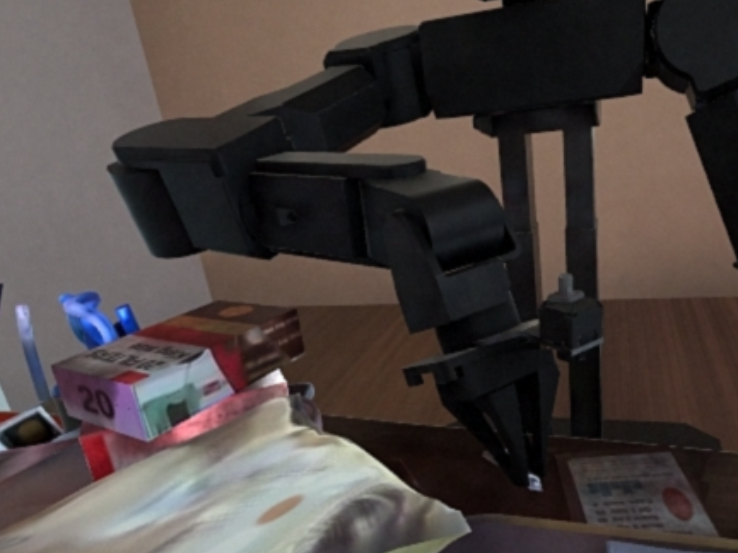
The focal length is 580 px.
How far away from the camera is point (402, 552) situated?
0.539 ft

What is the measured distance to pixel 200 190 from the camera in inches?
19.75

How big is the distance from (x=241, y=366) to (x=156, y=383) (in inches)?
1.61

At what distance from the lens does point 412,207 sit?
0.370 meters

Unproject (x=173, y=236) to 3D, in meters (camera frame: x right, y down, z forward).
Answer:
(-0.179, -0.035, 0.567)

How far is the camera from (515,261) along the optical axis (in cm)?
91.5

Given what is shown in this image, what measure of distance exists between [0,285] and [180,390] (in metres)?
0.179

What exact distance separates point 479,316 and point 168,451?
0.675 ft

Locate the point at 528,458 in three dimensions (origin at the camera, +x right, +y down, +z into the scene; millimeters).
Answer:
(110, 126, 386)

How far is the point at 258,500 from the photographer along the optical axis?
18.9 centimetres

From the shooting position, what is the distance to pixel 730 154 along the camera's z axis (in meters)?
0.636

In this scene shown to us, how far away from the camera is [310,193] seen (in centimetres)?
45.5

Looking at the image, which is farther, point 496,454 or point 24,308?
point 496,454

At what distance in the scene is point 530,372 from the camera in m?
0.358

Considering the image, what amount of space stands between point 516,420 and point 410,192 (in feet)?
0.529

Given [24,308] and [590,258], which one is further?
[590,258]

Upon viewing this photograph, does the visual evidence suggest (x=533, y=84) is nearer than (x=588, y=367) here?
Yes
